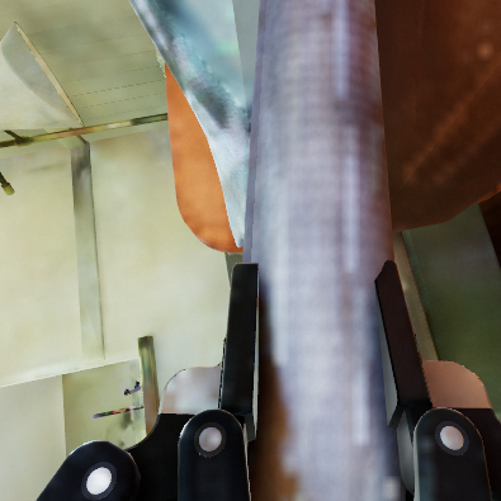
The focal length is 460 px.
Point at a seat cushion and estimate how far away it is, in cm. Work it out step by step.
Pixel: (312, 47)
Endpoints: (247, 191), (387, 183)
Apparent size = √((387 − 247)² + (191 − 183)²) = 140 px
Physical size ≈ 3.9 cm
Depth = focal length × physical size ÷ apparent size = 460 × 3.9 ÷ 140 = 12.8 cm
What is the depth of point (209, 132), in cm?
44.3
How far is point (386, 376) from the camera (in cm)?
9.9
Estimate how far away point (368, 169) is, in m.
0.124
